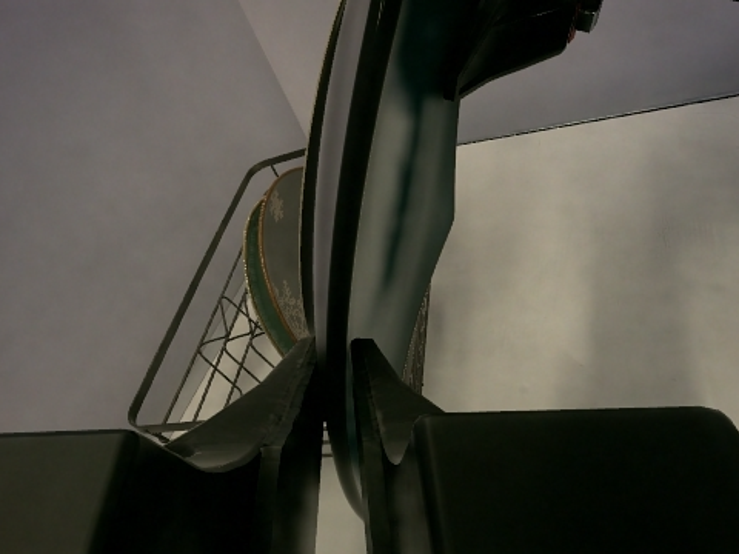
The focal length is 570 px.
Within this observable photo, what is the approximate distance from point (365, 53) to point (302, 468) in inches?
2.73

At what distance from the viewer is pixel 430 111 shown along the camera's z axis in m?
0.238

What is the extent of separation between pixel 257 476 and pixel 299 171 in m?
0.438

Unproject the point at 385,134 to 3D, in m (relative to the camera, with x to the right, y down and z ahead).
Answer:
(0.005, -0.041, 0.163)

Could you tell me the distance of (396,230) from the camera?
0.723 ft

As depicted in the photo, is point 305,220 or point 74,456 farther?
point 305,220

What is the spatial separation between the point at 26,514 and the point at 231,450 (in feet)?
0.142

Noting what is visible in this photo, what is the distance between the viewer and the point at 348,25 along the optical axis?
8.9 cm

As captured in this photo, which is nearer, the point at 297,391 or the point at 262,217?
the point at 297,391

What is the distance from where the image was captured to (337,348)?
0.101 m

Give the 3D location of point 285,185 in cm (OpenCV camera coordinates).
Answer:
(-7.1, -7.7, 47.5)

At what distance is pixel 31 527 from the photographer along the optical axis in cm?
3.2

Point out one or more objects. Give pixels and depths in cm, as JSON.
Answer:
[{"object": "black wire dish rack", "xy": [148, 377], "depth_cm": 50.6}]

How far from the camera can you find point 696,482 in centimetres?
3.5

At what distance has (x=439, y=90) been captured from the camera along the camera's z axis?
9.45 inches

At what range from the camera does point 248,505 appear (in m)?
0.069

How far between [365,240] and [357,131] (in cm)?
8.8
